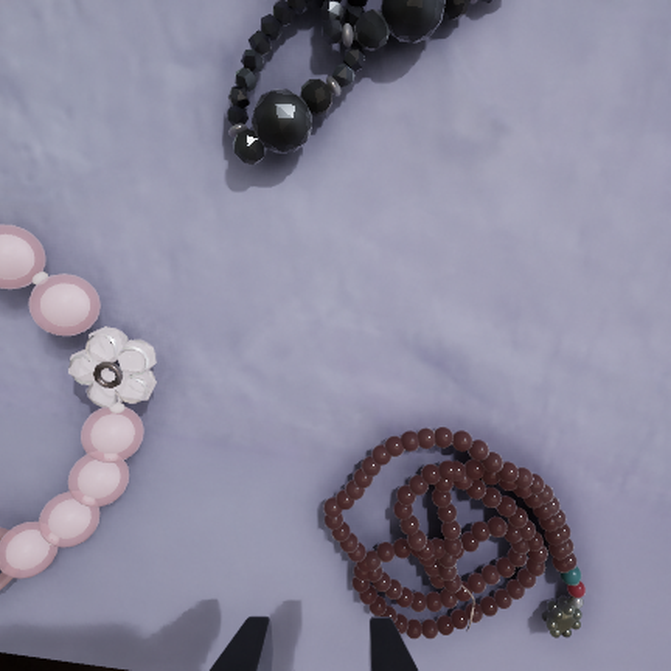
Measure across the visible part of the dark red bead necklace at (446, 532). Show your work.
Physical span ≈ 5.9 cm
Edge pixels: (331, 532), (571, 532)
Apparent span = 571 - 331 = 240 px
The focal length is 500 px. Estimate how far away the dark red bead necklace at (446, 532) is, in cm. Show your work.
Distance = focal length * physical span / apparent span = 500 * 5.9 / 240 = 12.3 cm
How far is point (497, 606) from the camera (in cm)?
13.3
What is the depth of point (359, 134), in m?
0.10
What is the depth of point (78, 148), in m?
0.10
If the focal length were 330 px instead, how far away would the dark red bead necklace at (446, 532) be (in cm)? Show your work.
Distance = focal length * physical span / apparent span = 330 * 5.9 / 240 = 8.1 cm
